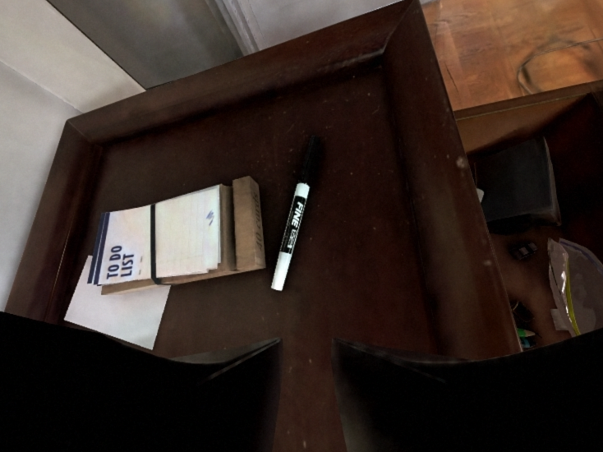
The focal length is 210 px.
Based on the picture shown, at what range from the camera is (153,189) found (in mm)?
247

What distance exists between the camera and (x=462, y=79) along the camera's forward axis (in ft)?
2.885

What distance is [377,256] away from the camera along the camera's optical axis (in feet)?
0.523

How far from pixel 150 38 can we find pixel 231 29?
52.0 cm

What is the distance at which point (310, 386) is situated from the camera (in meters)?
0.148

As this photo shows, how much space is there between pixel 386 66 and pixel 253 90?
129 mm

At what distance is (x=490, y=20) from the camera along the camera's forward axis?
91.5cm

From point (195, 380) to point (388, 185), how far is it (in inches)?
6.97

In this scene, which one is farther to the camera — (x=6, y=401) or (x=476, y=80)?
(x=476, y=80)

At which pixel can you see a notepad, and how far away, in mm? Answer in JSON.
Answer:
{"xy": [196, 232], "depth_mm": 183}

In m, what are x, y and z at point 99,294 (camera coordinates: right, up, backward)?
(-0.211, -0.072, -0.224)

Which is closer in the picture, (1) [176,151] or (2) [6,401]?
(2) [6,401]

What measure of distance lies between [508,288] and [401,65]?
0.239m

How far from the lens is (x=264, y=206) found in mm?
199

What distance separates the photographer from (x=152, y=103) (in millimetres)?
252

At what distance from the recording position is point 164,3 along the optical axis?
1.021 m

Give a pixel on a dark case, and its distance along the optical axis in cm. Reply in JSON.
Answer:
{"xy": [531, 199], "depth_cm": 20.4}

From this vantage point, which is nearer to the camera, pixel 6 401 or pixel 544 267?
pixel 6 401

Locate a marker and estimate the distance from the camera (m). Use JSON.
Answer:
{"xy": [279, 266], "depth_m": 0.168}

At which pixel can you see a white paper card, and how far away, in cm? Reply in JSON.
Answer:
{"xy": [131, 326], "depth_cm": 20.1}

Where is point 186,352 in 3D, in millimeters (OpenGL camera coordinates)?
(-98, -108, -180)
